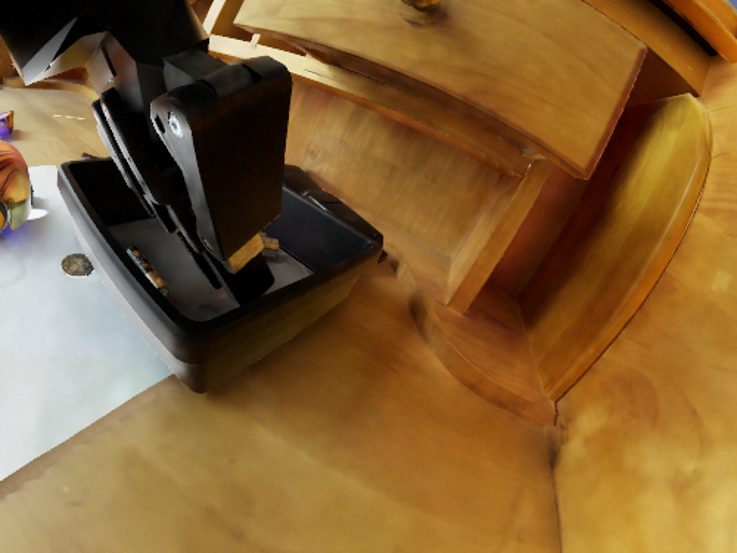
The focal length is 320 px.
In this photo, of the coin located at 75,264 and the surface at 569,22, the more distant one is the coin located at 75,264.
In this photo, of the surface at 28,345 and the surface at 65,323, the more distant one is the surface at 65,323.
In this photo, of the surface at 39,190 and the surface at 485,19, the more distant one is the surface at 39,190.
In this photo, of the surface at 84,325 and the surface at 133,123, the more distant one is the surface at 84,325.
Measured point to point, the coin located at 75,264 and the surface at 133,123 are 129 millimeters apart.
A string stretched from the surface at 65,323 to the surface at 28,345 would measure 24 millimeters.
